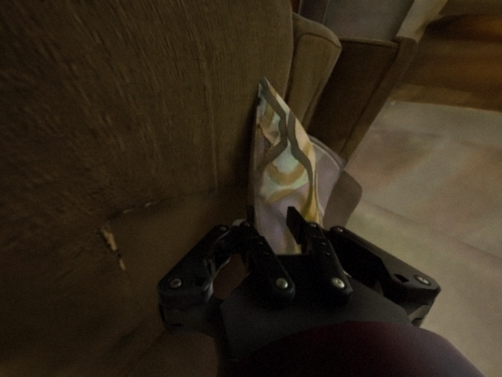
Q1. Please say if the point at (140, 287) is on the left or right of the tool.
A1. Left.

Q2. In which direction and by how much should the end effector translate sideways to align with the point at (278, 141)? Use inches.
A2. 1.2 in to the right.

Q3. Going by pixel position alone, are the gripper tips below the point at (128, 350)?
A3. No.

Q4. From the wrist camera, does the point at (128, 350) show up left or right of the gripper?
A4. Left.

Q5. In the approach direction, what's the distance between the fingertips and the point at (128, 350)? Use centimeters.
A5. 5.0 cm.

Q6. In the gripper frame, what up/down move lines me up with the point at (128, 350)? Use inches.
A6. 12.7 in down.

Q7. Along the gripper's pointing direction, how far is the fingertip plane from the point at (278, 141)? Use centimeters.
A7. 11.6 cm.

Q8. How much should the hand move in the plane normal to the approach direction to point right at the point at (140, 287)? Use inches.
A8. 7.2 in to the left and 5.1 in down.

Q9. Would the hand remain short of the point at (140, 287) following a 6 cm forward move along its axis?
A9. No.

